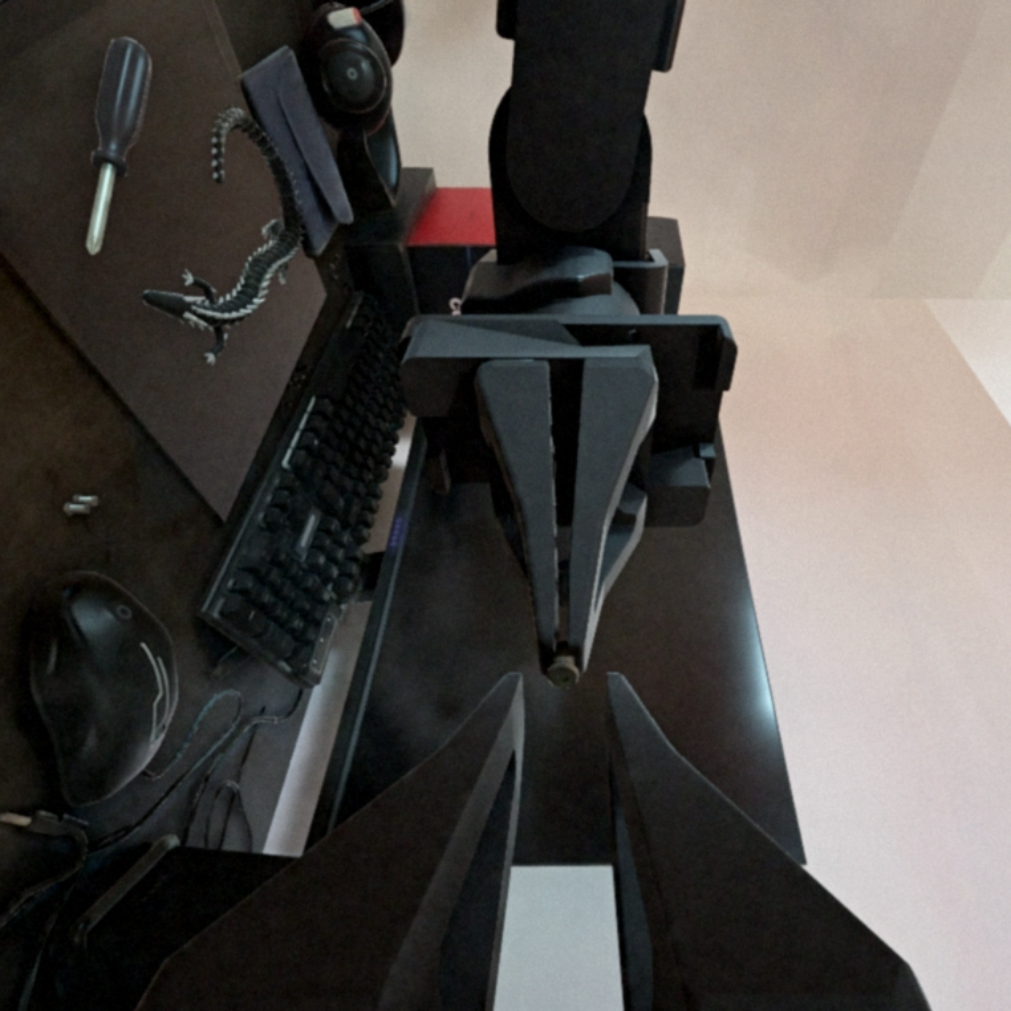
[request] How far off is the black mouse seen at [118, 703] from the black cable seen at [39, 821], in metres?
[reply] About 0.060 metres.
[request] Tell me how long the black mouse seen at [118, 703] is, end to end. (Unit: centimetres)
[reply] close to 11.9 centimetres
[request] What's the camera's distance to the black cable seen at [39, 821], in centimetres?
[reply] Depth: 28.3 centimetres.
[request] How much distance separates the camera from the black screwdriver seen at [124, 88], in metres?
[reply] The camera is 0.317 metres from the black screwdriver seen at [124, 88].
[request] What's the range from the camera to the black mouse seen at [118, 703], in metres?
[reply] Its depth is about 0.298 metres.
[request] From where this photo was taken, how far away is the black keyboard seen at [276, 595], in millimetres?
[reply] Looks like 465 millimetres.
